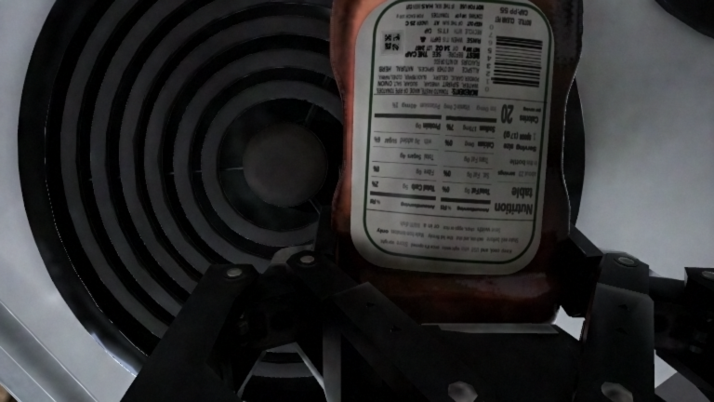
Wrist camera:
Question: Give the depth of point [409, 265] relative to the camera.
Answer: ~13 cm

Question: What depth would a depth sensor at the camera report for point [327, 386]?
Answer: ~11 cm

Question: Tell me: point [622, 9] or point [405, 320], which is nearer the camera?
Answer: Point [405, 320]

